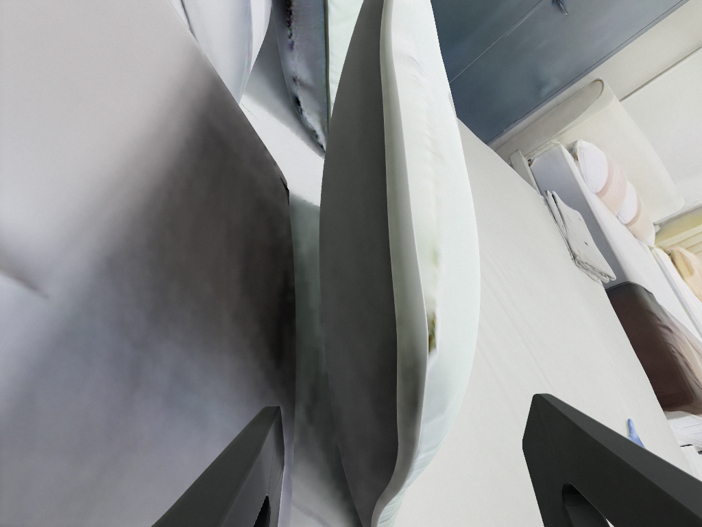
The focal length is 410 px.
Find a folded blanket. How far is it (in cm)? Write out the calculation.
Position in the image: (588, 255)
Edge pixels: (552, 191), (596, 269)
Span in the image = sqrt((596 - 552)**2 + (269 - 191)**2) = 90 px
Actual span ~ 35.8 cm
Depth = focal length * actual span / span in the image = 410 * 35.8 / 90 = 163.1 cm
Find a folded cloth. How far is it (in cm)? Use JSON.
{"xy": [585, 266], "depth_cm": 155.1}
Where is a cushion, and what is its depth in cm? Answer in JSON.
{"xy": [371, 182], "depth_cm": 10.0}
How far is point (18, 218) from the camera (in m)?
0.134
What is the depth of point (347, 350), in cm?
11.4
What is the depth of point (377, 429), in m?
0.111
